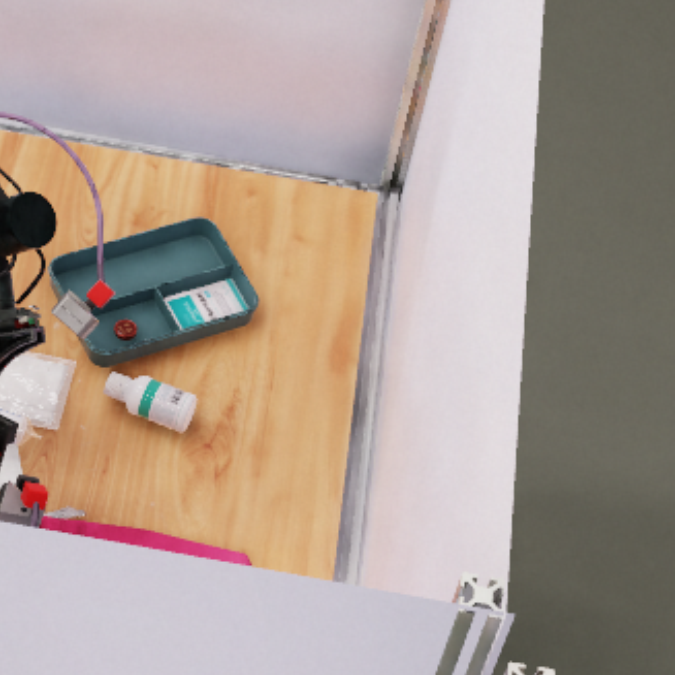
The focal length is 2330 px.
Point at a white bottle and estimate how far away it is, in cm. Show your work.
Location: (137, 401)
Opposite edges: (122, 388), (191, 415)
Span in the image = √((191 − 122)² + (415 − 388)²) = 74 px
Real span ≈ 8.3 cm
Distance from the camera = focal length × real span / span in the image = 2330 × 8.3 / 74 = 261.3 cm
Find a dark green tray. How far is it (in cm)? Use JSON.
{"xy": [149, 267], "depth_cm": 275.6}
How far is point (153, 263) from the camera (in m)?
2.76
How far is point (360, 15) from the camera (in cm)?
274.0
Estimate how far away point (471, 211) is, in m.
2.03
